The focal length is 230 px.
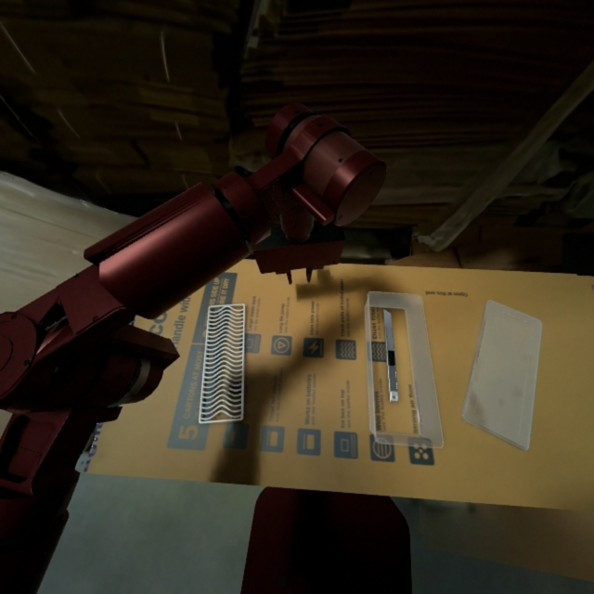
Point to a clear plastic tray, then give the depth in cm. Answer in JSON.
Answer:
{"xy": [423, 365], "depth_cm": 46.0}

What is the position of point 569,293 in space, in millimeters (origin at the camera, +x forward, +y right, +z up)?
(564, 666, 8)

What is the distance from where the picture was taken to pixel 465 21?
1.864 ft

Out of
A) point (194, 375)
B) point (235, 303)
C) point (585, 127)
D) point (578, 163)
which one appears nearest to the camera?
point (194, 375)

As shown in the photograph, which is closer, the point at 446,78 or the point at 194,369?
the point at 194,369

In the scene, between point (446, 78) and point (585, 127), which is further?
point (585, 127)

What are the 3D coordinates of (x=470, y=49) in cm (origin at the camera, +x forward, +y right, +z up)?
(60.2, 45.2, 64.5)

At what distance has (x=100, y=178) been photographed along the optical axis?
1.462 meters

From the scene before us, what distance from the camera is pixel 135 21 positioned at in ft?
2.442

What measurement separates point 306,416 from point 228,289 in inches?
13.38

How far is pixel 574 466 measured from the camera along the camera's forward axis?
428mm

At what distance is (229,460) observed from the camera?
435mm

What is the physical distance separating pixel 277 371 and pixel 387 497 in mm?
787

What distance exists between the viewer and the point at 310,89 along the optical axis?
2.864 feet

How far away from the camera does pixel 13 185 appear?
117.4cm

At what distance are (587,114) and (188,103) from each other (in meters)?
1.369

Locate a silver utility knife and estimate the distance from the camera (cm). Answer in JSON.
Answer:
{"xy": [389, 337], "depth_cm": 52.0}

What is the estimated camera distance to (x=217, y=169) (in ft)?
4.401

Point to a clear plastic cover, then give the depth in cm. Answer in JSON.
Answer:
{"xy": [514, 384], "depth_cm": 48.1}

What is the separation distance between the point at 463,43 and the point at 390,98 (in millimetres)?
210
